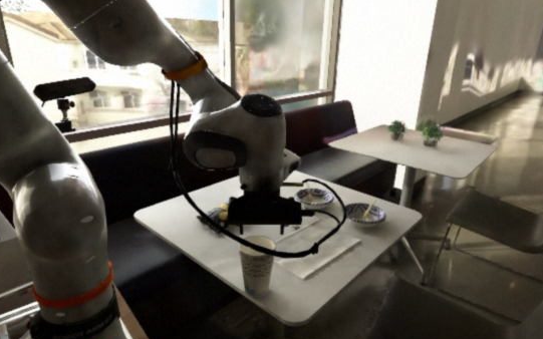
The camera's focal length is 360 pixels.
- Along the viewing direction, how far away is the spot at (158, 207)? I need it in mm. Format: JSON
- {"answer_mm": 1310}
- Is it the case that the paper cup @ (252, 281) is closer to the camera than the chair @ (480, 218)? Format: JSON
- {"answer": true}
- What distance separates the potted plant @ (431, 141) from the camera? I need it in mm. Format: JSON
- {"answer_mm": 2061}
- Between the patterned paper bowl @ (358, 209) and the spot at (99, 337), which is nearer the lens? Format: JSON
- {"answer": "spot at (99, 337)"}
